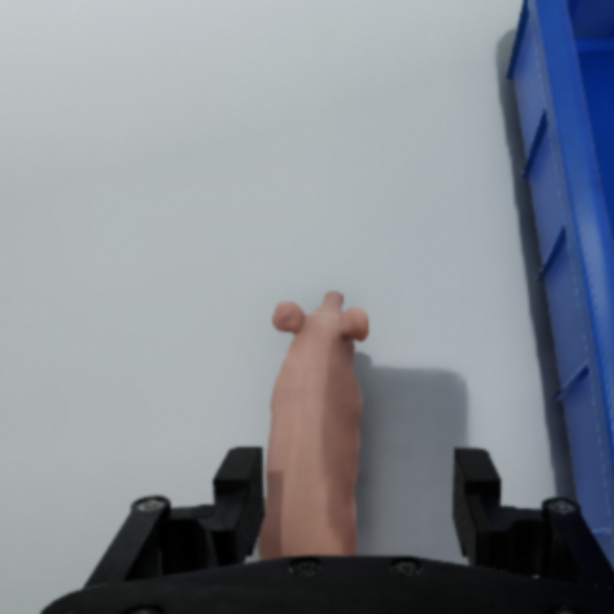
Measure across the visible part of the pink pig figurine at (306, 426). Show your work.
True size ≈ 2.7 cm
Edge pixels: (270, 424), (358, 429)
Size in the image = √((358 − 270)² + (429 − 424)²) = 88 px
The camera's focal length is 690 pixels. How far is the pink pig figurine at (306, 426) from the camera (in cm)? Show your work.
Depth = focal length × true size ÷ size in the image = 690 × 2.7 ÷ 88 = 21.2 cm
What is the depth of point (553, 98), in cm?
21.5
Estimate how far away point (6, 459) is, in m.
0.25
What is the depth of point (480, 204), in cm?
28.4
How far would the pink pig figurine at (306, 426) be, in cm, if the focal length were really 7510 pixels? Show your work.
Depth = focal length × true size ÷ size in the image = 7510 × 2.7 ÷ 88 = 230.4 cm
